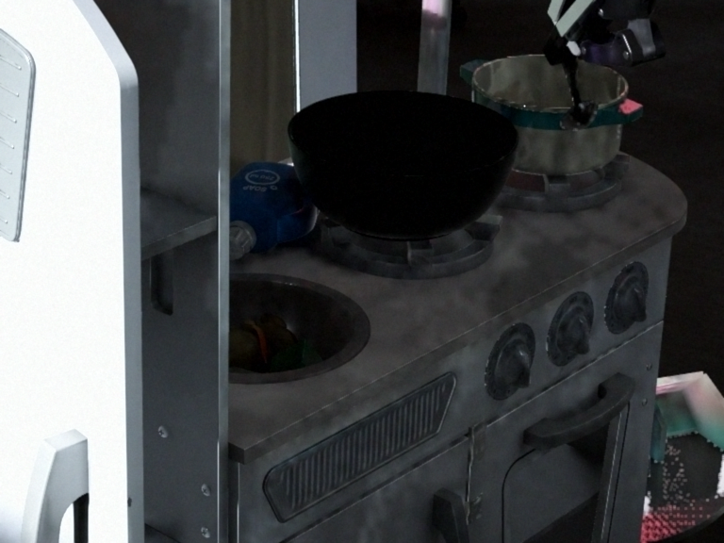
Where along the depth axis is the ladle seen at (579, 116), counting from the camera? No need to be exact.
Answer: 1.5 meters.
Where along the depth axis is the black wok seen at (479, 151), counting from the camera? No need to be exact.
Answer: 1.6 meters.
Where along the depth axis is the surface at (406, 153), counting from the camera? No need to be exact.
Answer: 1.6 meters.
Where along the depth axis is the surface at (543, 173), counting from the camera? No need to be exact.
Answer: 1.6 meters.
